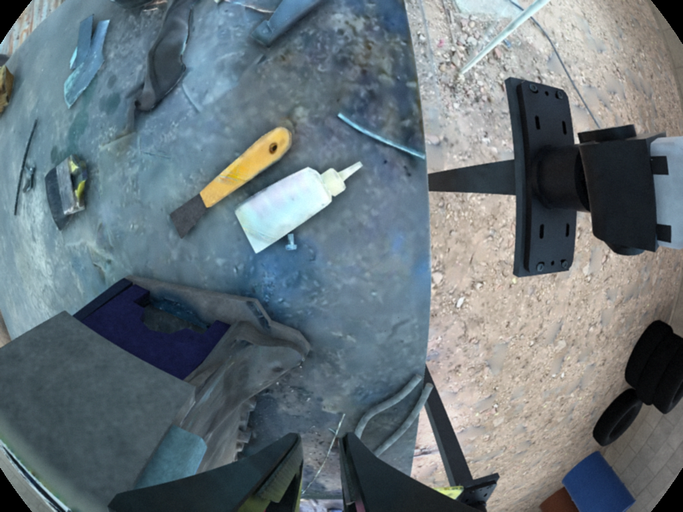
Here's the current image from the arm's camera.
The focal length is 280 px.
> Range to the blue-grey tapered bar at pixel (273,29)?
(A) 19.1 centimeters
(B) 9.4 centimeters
(A)
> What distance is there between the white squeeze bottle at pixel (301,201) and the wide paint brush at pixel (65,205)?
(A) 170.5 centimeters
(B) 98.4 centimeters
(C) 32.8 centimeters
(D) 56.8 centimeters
(C)
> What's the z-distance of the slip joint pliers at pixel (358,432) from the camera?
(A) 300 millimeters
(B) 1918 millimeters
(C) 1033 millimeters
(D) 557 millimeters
(A)
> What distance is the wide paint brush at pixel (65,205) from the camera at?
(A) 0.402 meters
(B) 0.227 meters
(B)
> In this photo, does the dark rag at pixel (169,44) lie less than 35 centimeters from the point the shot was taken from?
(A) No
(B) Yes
(B)
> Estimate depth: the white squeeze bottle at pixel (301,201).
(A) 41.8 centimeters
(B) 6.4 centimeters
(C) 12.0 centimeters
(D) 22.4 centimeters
(D)
